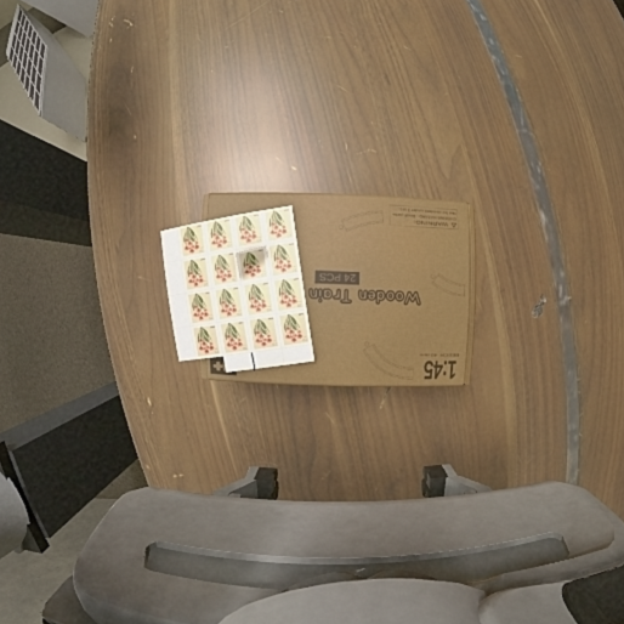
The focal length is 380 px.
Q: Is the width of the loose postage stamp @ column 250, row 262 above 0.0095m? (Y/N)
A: Y.
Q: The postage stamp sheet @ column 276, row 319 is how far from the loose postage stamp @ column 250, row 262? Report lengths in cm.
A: 4.4cm.
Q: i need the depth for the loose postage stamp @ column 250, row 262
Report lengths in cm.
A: 25.8cm.
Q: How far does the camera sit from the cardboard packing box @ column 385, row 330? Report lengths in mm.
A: 269mm.
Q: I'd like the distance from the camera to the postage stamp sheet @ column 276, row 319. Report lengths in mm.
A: 265mm.
